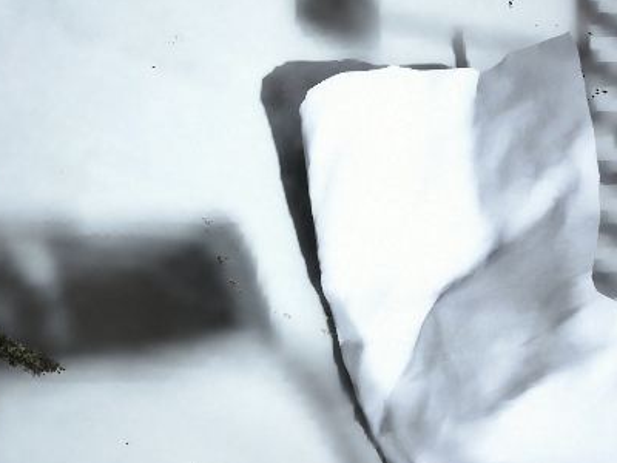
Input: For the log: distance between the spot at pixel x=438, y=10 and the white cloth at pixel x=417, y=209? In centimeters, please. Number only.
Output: 7.0
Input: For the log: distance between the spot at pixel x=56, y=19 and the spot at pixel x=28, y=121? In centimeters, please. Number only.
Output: 3.5
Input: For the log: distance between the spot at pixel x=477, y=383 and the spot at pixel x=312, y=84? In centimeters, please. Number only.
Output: 10.0
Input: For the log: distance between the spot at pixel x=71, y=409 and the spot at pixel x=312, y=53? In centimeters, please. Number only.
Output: 13.0
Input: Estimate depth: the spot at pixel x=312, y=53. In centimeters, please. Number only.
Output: 19.9
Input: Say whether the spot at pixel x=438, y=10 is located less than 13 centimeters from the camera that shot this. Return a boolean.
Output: False
